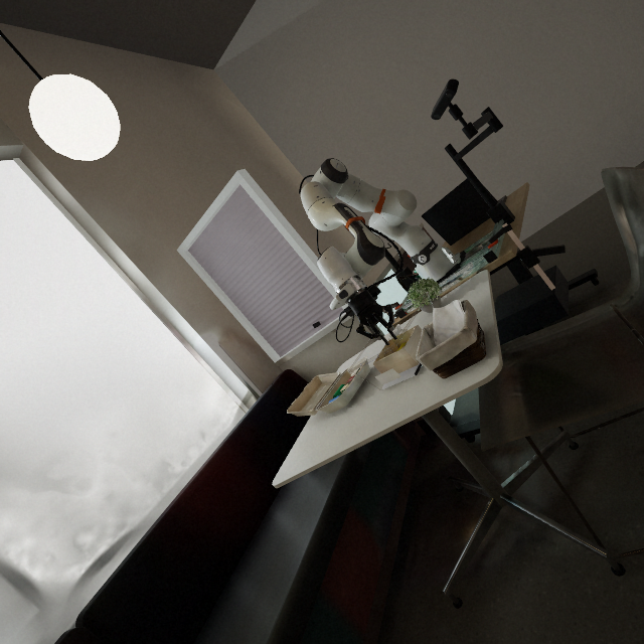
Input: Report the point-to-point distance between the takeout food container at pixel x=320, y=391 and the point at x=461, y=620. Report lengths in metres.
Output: 0.9
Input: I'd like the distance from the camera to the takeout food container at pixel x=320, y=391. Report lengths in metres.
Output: 1.5
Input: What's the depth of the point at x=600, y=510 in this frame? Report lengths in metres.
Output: 1.2
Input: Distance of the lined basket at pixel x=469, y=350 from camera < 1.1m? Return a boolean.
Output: true
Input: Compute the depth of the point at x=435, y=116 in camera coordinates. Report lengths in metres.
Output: 1.2
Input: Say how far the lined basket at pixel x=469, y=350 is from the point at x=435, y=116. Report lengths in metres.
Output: 0.8
